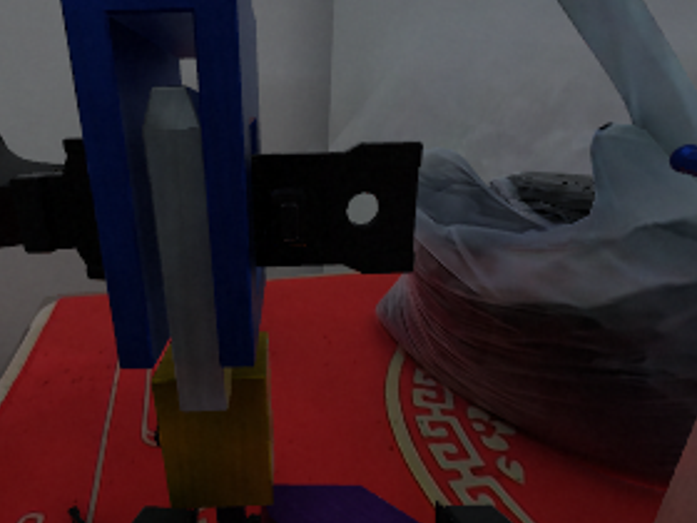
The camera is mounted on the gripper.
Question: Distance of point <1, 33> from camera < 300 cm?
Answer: Yes

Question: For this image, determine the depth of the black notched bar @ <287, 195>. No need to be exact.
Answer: 6 cm

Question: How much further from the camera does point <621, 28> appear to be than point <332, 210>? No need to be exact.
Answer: 18 cm

